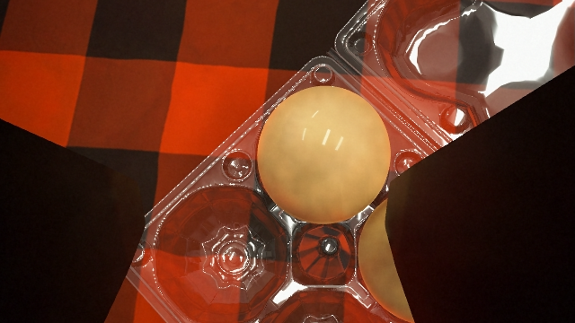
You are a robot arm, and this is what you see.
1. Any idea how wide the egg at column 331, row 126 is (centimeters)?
4.2
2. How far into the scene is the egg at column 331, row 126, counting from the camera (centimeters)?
14.1
